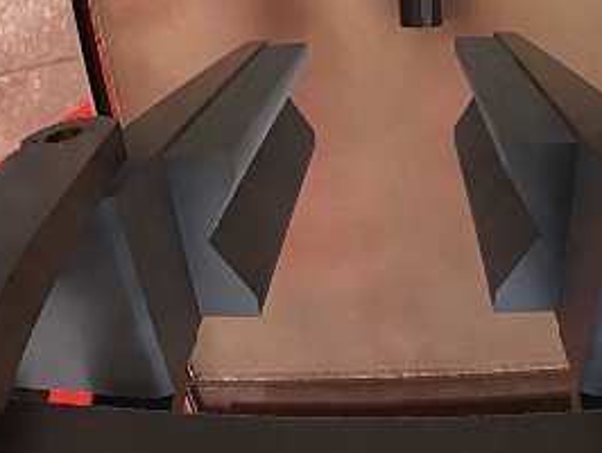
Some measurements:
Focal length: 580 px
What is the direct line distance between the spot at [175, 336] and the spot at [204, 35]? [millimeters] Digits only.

100

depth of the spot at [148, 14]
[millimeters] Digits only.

140

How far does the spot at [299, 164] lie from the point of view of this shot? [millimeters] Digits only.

100

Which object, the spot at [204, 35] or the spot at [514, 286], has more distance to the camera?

spot at [204, 35]

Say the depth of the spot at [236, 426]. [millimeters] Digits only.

25

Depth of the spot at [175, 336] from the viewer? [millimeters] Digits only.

62

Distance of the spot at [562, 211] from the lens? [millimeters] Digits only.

57

